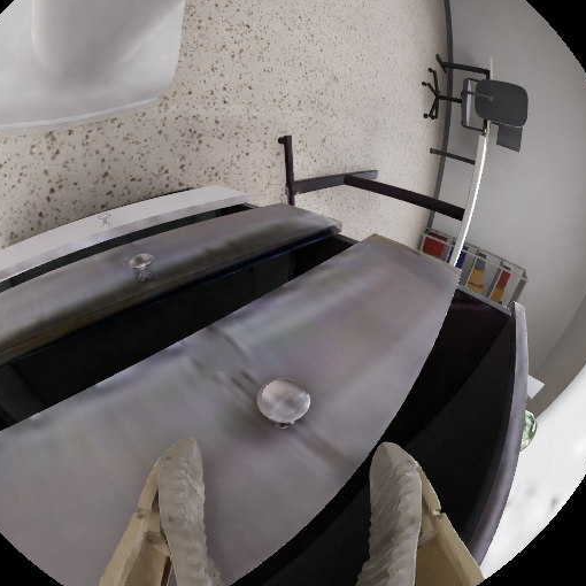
- camera-to-pixel (241, 337) distance (centimetres): 18.5
- pixel (183, 316) depth from viewpoint (centimetres): 44.3
- more distant: pixel (320, 89) or pixel (180, 459): pixel (320, 89)
- pixel (316, 40) observed depth (centimetres): 74.7
- pixel (176, 90) distance from viewpoint (centimetres): 51.7
